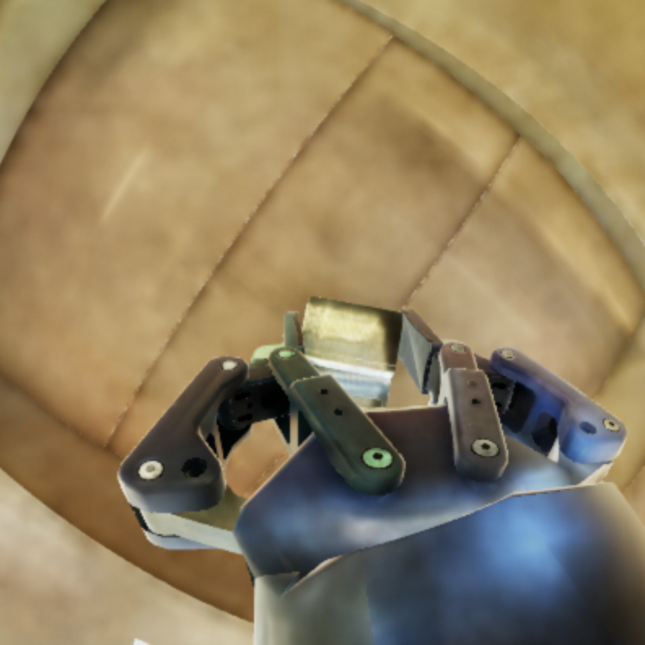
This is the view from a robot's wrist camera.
**I'm checking: the spot at pixel (178,515) further than 2 in from the camera? Reply YES or NO.**
YES

**The spot at pixel (373,298) — depth? Tell me briefly.**
Its depth is about 8.5 in.

**Of the spot at pixel (56,139) and the spot at pixel (69,606), which has the smaller depth? Tell me briefly.**
The spot at pixel (69,606).

**The spot at pixel (98,113) is how far from the camera? Tell me briefly.**
The spot at pixel (98,113) sits about 6.9 in away.

**camera to the spot at pixel (619,409) distance pls
Tell me briefly.**
The camera is 8.3 in from the spot at pixel (619,409).

